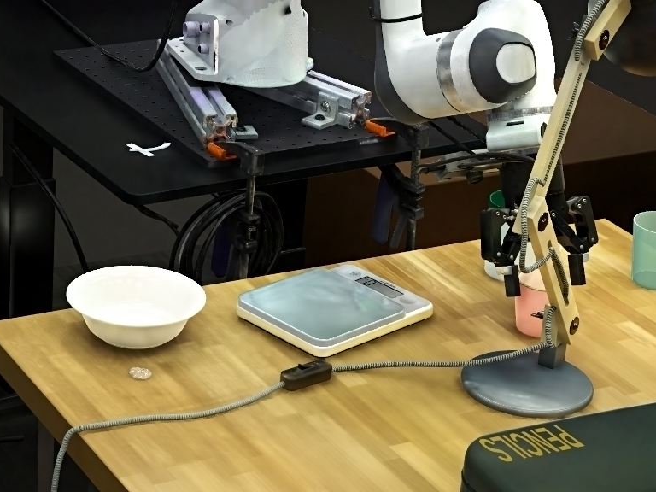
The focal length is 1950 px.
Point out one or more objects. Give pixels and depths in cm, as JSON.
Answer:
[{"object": "scale", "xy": [309, 301], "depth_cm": 229.8}, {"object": "white bowl", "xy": [147, 295], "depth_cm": 228.8}, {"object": "lamp cord switch", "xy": [307, 375], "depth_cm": 214.9}, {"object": "desk lamp cord", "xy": [538, 265], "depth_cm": 207.0}]

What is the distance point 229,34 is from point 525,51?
0.538m

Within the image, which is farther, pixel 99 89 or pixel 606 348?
pixel 99 89

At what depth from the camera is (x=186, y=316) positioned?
218.7 centimetres

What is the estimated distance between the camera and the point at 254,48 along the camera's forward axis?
2.622 m

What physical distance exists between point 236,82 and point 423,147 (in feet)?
0.879

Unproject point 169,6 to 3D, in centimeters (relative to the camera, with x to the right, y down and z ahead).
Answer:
(-25.7, -38.8, 315.6)

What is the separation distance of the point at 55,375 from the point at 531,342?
22.36 inches

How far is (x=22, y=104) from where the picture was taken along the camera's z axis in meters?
2.690

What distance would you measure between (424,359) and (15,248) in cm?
130.5

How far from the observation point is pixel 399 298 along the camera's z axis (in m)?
2.345

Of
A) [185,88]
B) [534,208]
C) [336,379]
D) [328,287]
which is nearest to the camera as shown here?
[534,208]

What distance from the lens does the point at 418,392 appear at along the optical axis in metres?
2.168

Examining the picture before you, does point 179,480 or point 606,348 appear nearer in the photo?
point 179,480

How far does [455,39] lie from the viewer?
7.250 ft

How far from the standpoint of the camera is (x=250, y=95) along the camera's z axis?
2779 millimetres

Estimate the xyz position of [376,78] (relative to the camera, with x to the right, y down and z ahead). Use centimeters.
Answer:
(5.6, -19.6, 227.1)

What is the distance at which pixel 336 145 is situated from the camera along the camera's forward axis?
104.18 inches
